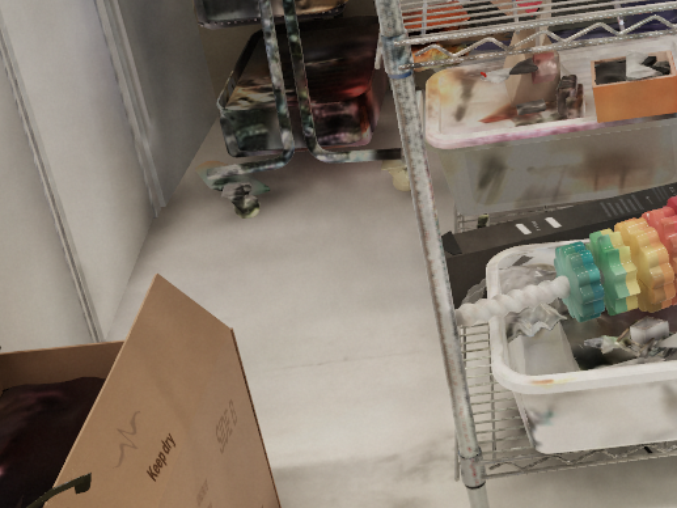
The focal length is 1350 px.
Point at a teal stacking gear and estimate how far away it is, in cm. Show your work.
Pixel: (583, 279)
Opposite edges: (568, 245), (591, 319)
Size in pixels = √((591 - 568)² + (319 - 245)²) = 77 px
Physical size ≈ 9.9 cm
Distance from the camera = focal length × physical size / size in pixels = 1350 × 9.9 / 77 = 173.6 cm
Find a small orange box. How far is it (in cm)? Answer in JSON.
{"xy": [612, 104], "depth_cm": 211.7}
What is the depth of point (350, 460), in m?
1.948
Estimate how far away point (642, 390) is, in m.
1.644
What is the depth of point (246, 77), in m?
2.767
